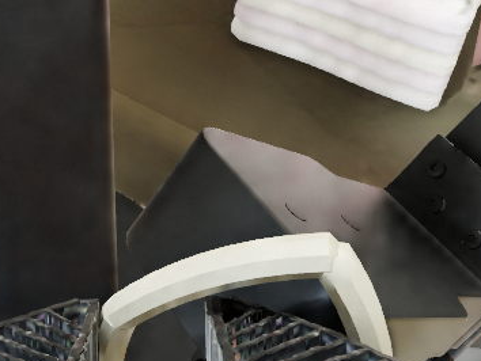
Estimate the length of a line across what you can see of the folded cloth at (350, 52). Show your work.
Actual size ≈ 25.1 cm
Edge pixels: (233, 12), (446, 85)
Size in pixels = √((446 - 233)² + (85 - 12)²) = 225 px
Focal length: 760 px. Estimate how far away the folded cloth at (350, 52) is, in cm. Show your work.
Depth = focal length × actual size / size in pixels = 760 × 25.1 / 225 = 84.8 cm
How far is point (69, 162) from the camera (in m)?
0.433
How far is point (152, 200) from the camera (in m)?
0.143
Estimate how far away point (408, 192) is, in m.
0.186
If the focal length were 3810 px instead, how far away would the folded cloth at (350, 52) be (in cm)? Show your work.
Depth = focal length × actual size / size in pixels = 3810 × 25.1 / 225 = 425.0 cm
